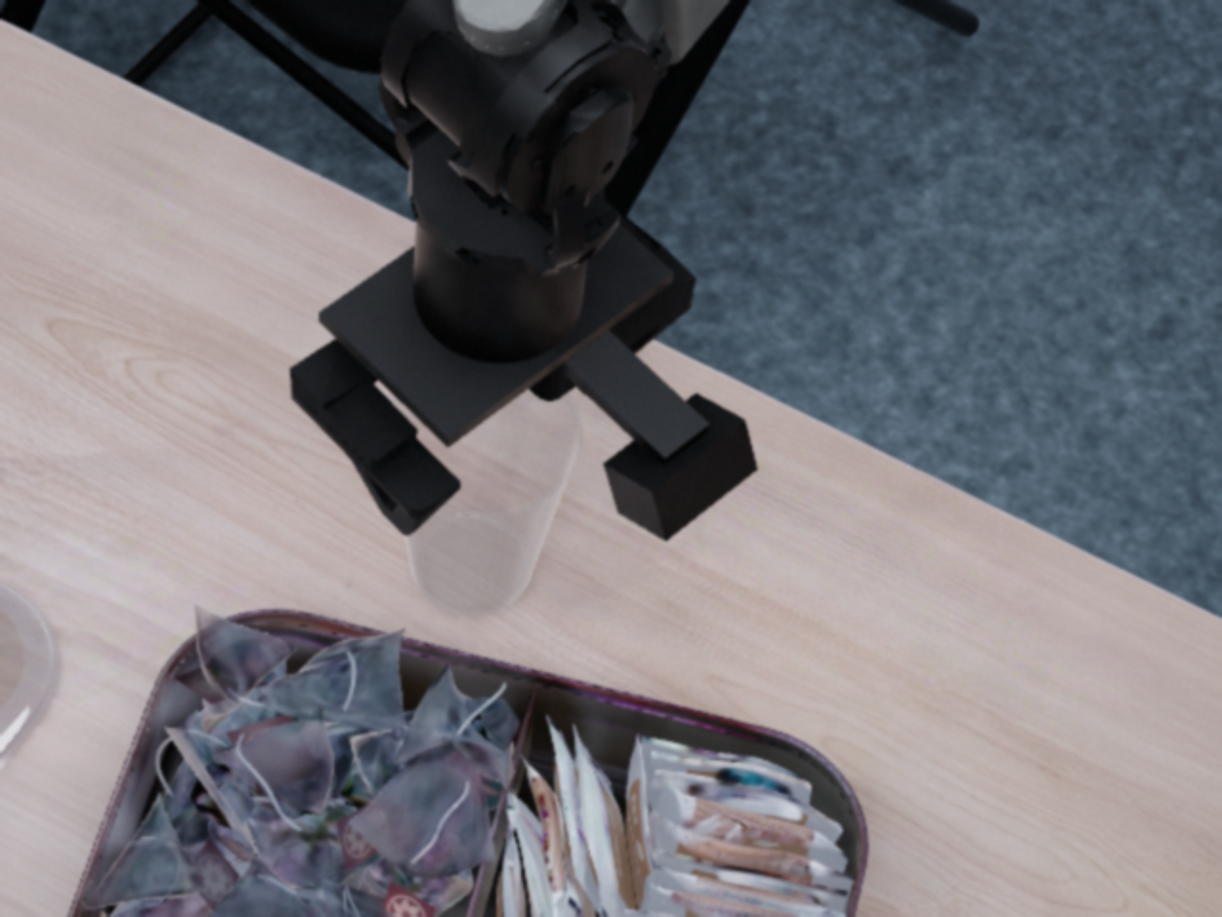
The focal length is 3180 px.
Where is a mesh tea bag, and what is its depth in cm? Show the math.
Pixel: (422, 824)
Endpoints: (400, 768), (440, 878)
Size in pixels = sqrt((440 - 400)**2 + (878 - 768)**2) = 117 px
Actual size ~ 4.1 cm
Distance = focal length * actual size / size in pixels = 3180 * 4.1 / 117 = 111.4 cm
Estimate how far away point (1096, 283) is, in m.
2.069
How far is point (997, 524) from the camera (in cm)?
124.4
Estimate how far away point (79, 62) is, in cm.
133.5
